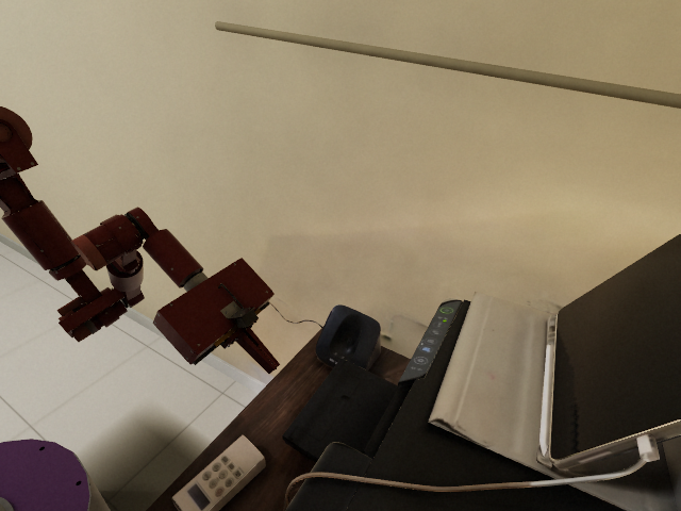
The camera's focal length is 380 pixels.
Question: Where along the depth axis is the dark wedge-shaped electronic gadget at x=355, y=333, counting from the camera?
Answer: 70.4 cm

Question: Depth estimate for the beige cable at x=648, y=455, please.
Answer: 28.9 cm

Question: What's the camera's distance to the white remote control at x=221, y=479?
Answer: 50.9 cm

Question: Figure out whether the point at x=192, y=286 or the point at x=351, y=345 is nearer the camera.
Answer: the point at x=192, y=286

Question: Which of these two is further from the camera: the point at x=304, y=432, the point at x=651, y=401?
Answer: the point at x=304, y=432

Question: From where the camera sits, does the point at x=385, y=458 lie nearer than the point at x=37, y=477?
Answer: yes

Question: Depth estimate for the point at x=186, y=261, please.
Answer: 58.1 cm

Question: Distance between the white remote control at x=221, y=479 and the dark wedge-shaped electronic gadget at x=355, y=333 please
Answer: 31.1 cm

